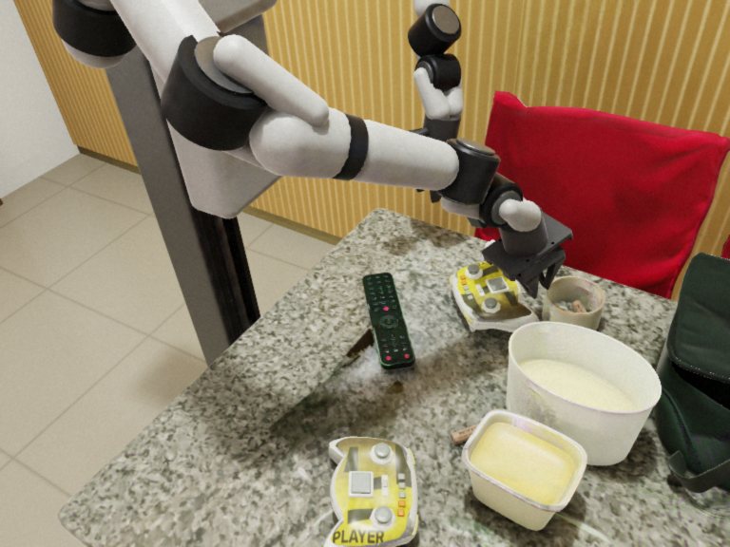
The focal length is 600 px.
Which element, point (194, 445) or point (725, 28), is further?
point (725, 28)

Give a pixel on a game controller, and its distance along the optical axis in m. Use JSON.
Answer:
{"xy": [357, 485], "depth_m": 0.665}

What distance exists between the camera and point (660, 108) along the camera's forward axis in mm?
1318

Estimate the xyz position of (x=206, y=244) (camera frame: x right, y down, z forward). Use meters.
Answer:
(-0.287, -0.053, 1.088)

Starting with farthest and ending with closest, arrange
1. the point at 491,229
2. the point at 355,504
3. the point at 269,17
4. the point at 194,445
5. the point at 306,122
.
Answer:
1. the point at 269,17
2. the point at 491,229
3. the point at 194,445
4. the point at 355,504
5. the point at 306,122

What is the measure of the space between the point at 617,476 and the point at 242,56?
618mm

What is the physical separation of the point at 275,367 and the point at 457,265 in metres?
0.356

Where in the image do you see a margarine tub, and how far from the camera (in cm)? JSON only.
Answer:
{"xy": [523, 487], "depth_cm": 64.4}

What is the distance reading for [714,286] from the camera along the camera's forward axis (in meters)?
0.771

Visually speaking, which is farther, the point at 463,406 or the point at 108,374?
the point at 108,374

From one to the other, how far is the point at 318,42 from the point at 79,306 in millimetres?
1204

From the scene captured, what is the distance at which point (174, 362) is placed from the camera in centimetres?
184.9

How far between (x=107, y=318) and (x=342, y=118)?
170.8cm

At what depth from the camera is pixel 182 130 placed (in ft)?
1.719

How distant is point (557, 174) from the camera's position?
1.025 metres

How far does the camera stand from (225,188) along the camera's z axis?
90.7 cm

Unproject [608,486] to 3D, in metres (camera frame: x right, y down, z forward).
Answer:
(0.285, 0.249, 0.701)

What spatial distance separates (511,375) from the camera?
0.729 meters

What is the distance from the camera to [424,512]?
68.9 cm
